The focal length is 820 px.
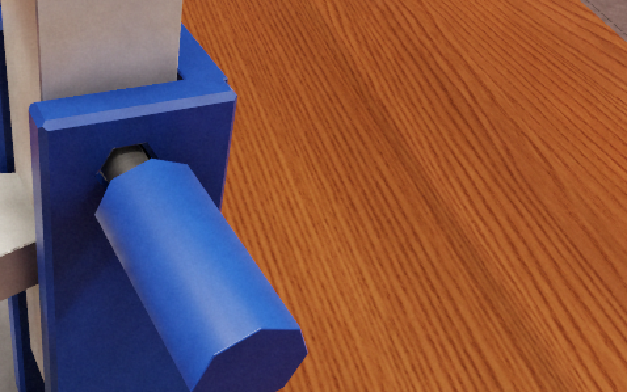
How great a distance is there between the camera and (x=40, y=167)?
0.424 ft

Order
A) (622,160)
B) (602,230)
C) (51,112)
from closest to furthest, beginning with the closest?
(51,112) → (602,230) → (622,160)

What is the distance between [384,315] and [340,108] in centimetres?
12.7

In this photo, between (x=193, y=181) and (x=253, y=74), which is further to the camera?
(x=253, y=74)

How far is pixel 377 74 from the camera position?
409 millimetres

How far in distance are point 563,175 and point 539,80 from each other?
0.081 m

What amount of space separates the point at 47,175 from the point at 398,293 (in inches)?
7.11

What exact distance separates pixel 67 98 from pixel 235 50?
0.913 ft

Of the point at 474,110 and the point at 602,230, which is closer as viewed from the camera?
the point at 602,230

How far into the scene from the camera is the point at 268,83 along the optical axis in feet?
1.262

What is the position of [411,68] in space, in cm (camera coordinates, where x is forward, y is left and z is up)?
(41.9, -4.8, 6.3)

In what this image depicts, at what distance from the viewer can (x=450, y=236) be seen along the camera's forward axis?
0.321 m

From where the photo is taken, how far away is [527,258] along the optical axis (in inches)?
12.56

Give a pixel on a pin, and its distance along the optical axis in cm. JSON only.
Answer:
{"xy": [159, 234], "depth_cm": 11.7}

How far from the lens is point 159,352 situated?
6.86 inches

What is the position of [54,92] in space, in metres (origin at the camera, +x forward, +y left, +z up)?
(0.130, 0.042, 0.017)

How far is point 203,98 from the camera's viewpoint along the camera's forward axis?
138 mm

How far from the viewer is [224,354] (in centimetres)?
10.4
